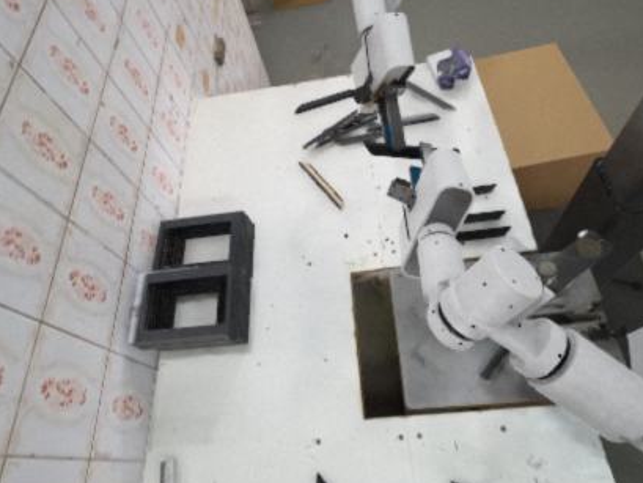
The vector from the surface at (176, 156) to the surface at (113, 329) has a length of 46 cm.
Seen from the camera, the surface at (568, 156) lies at a depth of 141 cm.
The surface at (376, 394) and the surface at (381, 354) are 14 cm apart.
The surface at (381, 354) sits 166 cm from the camera.
Seen from the camera, the surface at (313, 112) lies further off than the surface at (113, 329) by about 37 cm.
The distance from the surface at (313, 112) to the surface at (568, 156) is 88 cm.
